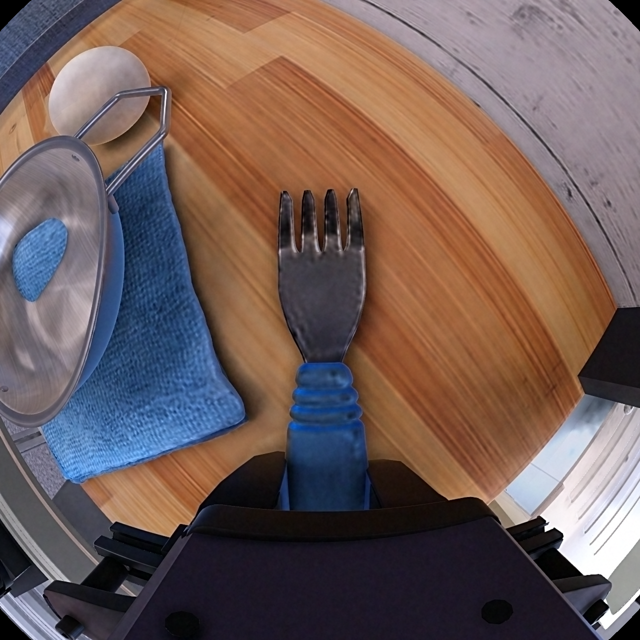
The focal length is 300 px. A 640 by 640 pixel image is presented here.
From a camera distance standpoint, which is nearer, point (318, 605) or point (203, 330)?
point (318, 605)

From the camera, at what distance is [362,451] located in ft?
0.242

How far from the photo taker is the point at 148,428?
0.083 meters

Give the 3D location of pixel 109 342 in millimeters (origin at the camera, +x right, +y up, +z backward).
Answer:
(-75, -8, -87)

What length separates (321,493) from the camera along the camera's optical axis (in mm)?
71

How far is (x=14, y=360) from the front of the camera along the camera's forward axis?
7.5 centimetres

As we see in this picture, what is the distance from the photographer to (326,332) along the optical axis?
81mm

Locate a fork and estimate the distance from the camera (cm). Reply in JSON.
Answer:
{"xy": [323, 422], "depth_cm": 7.3}

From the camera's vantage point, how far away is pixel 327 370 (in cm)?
7.6

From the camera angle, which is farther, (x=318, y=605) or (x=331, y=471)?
(x=331, y=471)

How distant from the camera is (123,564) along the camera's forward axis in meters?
0.036

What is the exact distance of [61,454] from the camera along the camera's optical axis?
0.282 feet

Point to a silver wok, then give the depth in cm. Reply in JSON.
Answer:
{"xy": [33, 373], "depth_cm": 7.8}

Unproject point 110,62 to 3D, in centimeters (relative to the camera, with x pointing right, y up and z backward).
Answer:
(-8.0, 9.8, -6.2)

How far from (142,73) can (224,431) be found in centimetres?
14.3

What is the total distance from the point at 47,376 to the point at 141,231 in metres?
0.069

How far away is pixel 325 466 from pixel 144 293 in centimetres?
7.8

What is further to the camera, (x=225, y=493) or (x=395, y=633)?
(x=225, y=493)

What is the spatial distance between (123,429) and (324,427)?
0.072 meters
